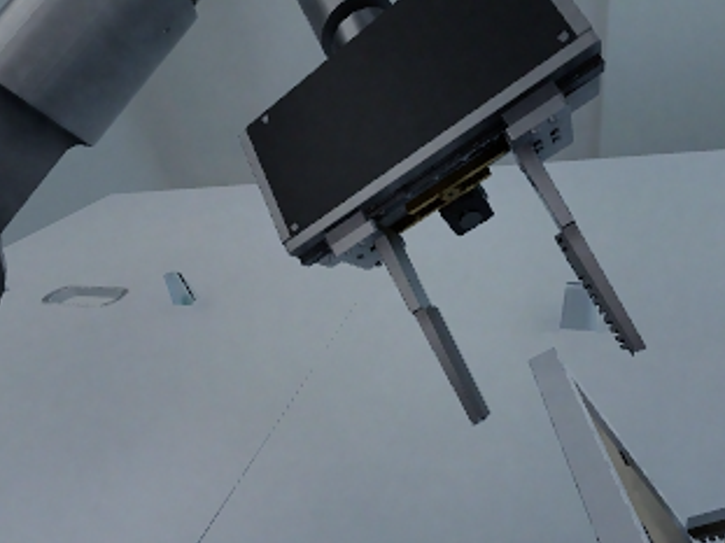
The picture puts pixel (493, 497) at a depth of 388 millimetres.
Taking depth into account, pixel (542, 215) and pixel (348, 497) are 625 millimetres apart.
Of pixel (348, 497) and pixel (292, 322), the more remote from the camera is pixel (292, 322).
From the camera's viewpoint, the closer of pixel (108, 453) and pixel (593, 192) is pixel (108, 453).
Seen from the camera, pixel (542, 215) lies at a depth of 832 millimetres.
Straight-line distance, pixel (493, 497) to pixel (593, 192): 686 millimetres.
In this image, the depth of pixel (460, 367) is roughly 193 millimetres.
